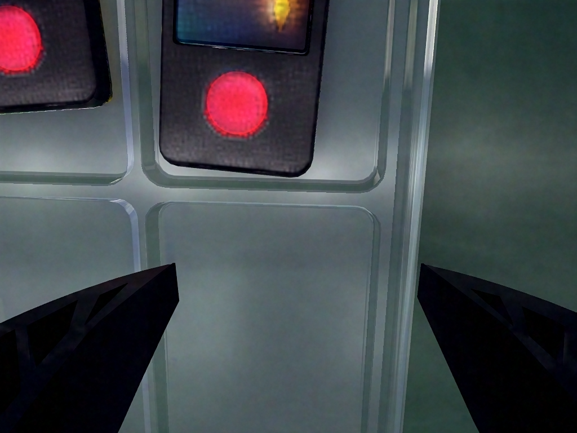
**What about pixel (14, 48), within 7 cm of the jaw tips? (yes/no)**
No

**Forward distance along the gripper's pointing direction, fingertips to pixel (302, 158)?**
4.7 cm

**Check whether pixel (283, 162) sits less than 8.6 cm away from the jaw tips. (yes/no)**
Yes

**In the image from the wrist camera, what shift lines the gripper up on pixel (302, 158)?**
0.3 cm right, 2.7 cm up

